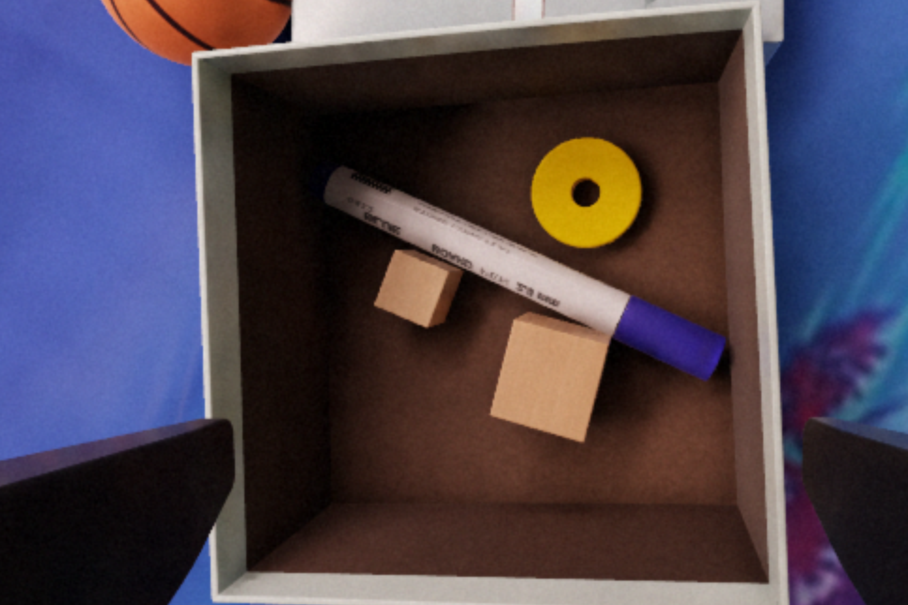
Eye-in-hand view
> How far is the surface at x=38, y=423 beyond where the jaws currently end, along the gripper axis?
approximately 0.162 metres
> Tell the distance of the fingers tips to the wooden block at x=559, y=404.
approximately 0.106 metres
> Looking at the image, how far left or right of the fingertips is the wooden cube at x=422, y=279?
0.032 metres left
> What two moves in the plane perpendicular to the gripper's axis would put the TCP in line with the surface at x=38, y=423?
0.185 metres left / 0.052 metres down
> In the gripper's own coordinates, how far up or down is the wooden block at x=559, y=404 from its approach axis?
0.026 metres down
